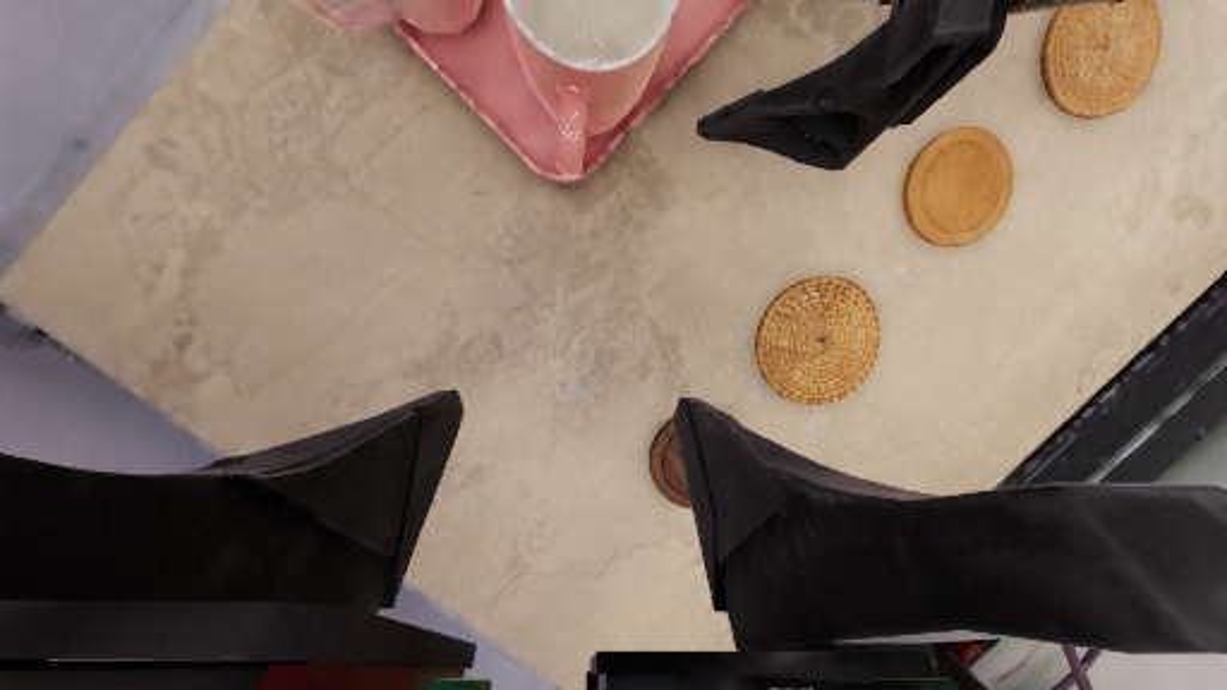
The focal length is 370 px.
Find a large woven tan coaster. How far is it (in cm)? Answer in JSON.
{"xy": [806, 334], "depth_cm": 30.4}
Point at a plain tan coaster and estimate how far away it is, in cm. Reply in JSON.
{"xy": [959, 212], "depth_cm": 29.9}
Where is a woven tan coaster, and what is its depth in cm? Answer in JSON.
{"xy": [1096, 41], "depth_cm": 28.6}
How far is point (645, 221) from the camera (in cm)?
28.4
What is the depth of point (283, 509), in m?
0.069
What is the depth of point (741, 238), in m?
0.293
